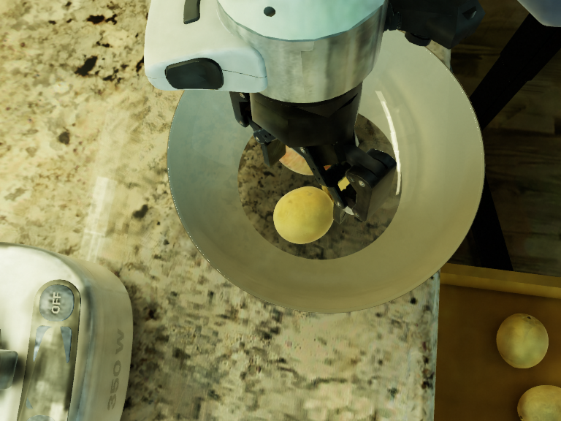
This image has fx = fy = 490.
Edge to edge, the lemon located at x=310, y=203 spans 6.3 cm.
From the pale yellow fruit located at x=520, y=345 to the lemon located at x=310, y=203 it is 34.7 cm.
